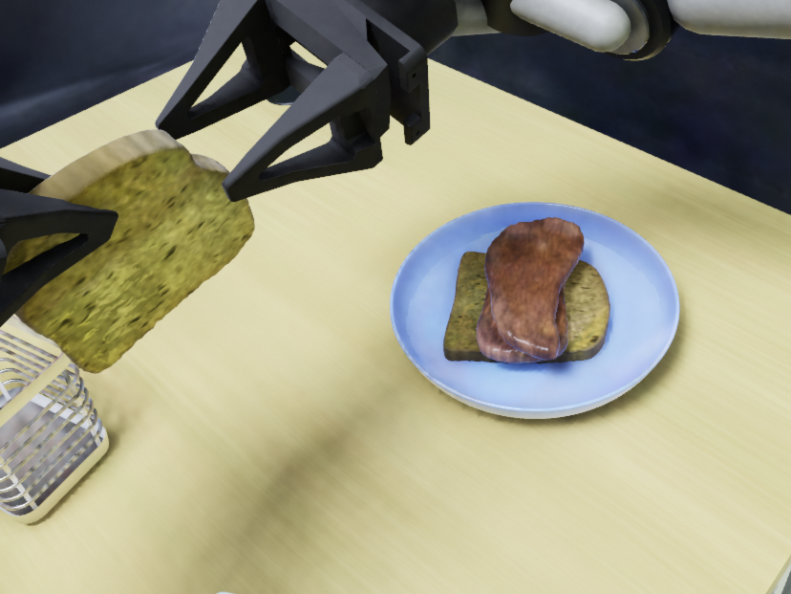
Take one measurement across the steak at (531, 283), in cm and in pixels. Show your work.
True size ≈ 5.7 cm
Edge pixels: (485, 272), (559, 290)
Apparent size = √((559 - 485)² + (290 - 272)²) = 76 px
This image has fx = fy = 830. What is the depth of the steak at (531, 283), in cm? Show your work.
Distance = focal length × true size / apparent size = 830 × 5.7 / 76 = 62.2 cm
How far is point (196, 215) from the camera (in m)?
0.377
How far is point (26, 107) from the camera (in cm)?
100.1
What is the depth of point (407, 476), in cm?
53.2
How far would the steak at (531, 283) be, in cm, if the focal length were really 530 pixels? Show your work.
Distance = focal length × true size / apparent size = 530 × 5.7 / 76 = 39.8 cm
